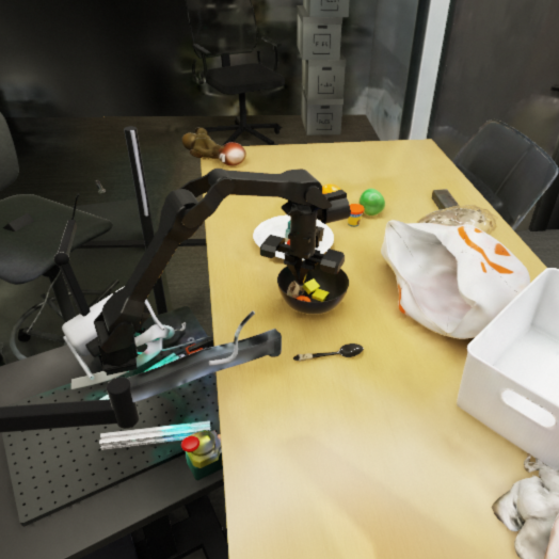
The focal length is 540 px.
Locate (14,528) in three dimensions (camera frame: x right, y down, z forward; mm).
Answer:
(-489, 463, 1045)

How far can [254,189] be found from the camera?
1.038m

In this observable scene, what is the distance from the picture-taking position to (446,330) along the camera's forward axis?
1169mm

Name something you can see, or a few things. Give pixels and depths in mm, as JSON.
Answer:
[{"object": "white plastic bin", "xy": [547, 339], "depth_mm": 1198}, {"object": "grey cloth", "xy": [537, 497], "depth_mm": 828}, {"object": "white bag", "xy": [444, 290], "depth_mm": 1318}]

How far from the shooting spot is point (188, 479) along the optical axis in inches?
44.13

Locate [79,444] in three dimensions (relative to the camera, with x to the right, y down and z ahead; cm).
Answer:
(-41.8, 34.7, 117.3)

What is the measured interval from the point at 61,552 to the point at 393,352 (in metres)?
0.743

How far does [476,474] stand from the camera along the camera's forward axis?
934 mm

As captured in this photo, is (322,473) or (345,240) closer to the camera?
(322,473)

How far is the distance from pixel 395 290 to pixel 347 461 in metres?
0.519

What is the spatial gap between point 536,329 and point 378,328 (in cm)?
37.7

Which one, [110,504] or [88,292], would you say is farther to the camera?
[88,292]

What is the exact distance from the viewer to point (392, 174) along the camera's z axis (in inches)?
73.42

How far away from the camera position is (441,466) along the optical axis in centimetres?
94.7

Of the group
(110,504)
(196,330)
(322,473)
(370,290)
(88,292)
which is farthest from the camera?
(88,292)

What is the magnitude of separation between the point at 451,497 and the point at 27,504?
794 mm

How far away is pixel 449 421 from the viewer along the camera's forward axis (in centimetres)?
102.4

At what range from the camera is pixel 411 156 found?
198.6 centimetres
